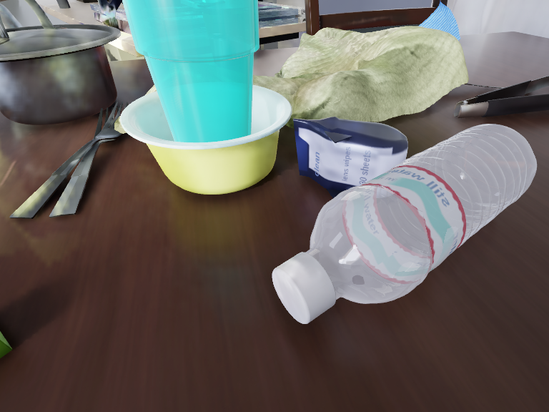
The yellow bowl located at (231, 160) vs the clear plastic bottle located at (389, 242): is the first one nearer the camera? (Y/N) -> N
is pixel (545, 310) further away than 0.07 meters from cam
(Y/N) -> Y
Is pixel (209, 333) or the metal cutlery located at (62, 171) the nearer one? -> pixel (209, 333)
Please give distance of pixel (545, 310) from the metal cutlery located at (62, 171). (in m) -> 0.376 meters
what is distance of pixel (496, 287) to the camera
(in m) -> 0.169 meters
